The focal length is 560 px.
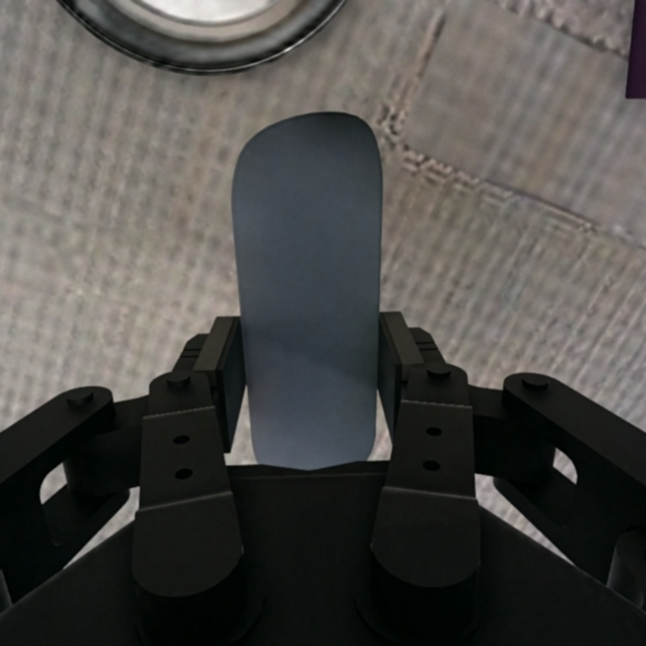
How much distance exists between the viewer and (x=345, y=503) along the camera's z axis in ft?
0.268

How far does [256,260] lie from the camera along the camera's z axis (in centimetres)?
14.3

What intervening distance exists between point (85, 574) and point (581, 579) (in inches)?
2.42

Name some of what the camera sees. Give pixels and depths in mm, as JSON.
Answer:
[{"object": "blue-grey utensil", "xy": [291, 324], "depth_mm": 150}]

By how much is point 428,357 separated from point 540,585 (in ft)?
0.240

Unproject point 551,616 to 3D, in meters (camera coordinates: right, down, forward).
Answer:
(0.026, 0.033, 0.063)

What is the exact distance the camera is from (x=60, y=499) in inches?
4.42

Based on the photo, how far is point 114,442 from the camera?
0.359ft

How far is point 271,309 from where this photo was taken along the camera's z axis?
14.9cm

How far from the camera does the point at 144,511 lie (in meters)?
0.069

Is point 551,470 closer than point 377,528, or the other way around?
point 377,528

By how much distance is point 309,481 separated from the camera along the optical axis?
0.086 metres

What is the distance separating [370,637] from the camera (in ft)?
0.201

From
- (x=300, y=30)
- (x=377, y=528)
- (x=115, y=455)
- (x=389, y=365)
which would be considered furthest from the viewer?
(x=300, y=30)

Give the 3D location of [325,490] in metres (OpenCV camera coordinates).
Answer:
(0.000, 0.025, 0.084)

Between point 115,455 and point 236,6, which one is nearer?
point 115,455

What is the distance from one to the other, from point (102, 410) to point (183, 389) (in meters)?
0.016

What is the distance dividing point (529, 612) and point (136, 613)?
0.147ft
